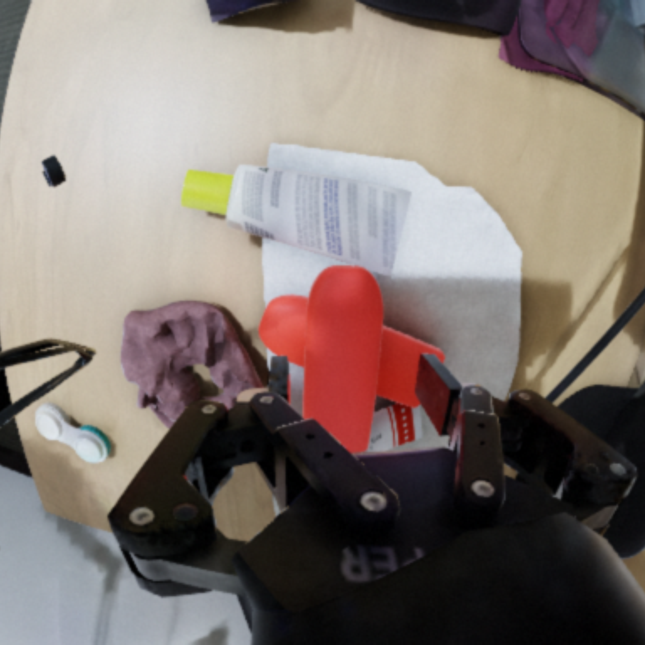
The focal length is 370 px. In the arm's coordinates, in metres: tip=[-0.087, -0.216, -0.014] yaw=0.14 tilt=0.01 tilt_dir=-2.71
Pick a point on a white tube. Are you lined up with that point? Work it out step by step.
White tube: at (343, 220)
Where the gripper would land: (347, 358)
Offset right in the image ≈ -0.001 m
Offset up in the image ≈ 0.068 m
Image right, in the arm's axes = (cos(yaw), sin(yaw)) = (cos(0.14), sin(0.14)) = (0.990, 0.140)
Image up, in the arm's axes = (-sin(yaw), cos(yaw)) = (-0.140, 0.990)
Move = offset right × image right + offset up × image up = -0.001 × (0.990, 0.140) + 0.068 × (-0.140, 0.990) = (-0.011, 0.067) m
Target = tip + move = (-0.087, -0.216) + (-0.011, 0.067) = (-0.098, -0.149) m
Distance to move = √((-0.011)² + 0.067²) = 0.068 m
Lined up (within 0.02 m)? 0.068 ≥ 0.02, so no
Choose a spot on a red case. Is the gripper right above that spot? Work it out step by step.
Red case: at (336, 293)
Where the gripper would land: (347, 358)
Offset right in the image ≈ -0.006 m
Offset up in the image ≈ 0.034 m
Image right, in the arm's axes = (cos(yaw), sin(yaw)) = (cos(0.14), sin(0.14)) = (0.990, 0.140)
Image up, in the arm's axes = (-sin(yaw), cos(yaw)) = (-0.140, 0.990)
Move = offset right × image right + offset up × image up = -0.006 × (0.990, 0.140) + 0.034 × (-0.140, 0.990) = (-0.011, 0.033) m
Target = tip + move = (-0.087, -0.216) + (-0.011, 0.033) = (-0.098, -0.183) m
Distance to move = √((-0.011)² + 0.033²) = 0.035 m
Lined up (within 0.02 m)? 0.035 ≥ 0.02, so no
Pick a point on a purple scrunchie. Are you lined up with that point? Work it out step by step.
Purple scrunchie: at (150, 336)
Where the gripper would land: (347, 358)
Offset right in the image ≈ -0.109 m
Offset up in the image ≈ 0.005 m
Image right, in the arm's axes = (cos(yaw), sin(yaw)) = (cos(0.14), sin(0.14)) = (0.990, 0.140)
Image up, in the arm's axes = (-sin(yaw), cos(yaw)) = (-0.140, 0.990)
Move = offset right × image right + offset up × image up = -0.109 × (0.990, 0.140) + 0.005 × (-0.140, 0.990) = (-0.109, -0.010) m
Target = tip + move = (-0.087, -0.216) + (-0.109, -0.010) = (-0.196, -0.226) m
Distance to move = √((-0.109)² + (-0.010)²) = 0.109 m
Lined up (within 0.02 m)? 0.109 ≥ 0.02, so no
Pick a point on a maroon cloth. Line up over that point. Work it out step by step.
Maroon cloth: at (573, 15)
Where the gripper would land: (347, 358)
Offset right in the image ≈ 0.174 m
Offset up in the image ≈ 0.241 m
Image right, in the arm's axes = (cos(yaw), sin(yaw)) = (cos(0.14), sin(0.14)) = (0.990, 0.140)
Image up, in the arm's axes = (-sin(yaw), cos(yaw)) = (-0.140, 0.990)
Move = offset right × image right + offset up × image up = 0.174 × (0.990, 0.140) + 0.241 × (-0.140, 0.990) = (0.139, 0.263) m
Target = tip + move = (-0.087, -0.216) + (0.139, 0.263) = (0.052, 0.047) m
Distance to move = √(0.139² + 0.263²) = 0.297 m
Lined up already (within 0.02 m)? 0.297 ≥ 0.02, so no
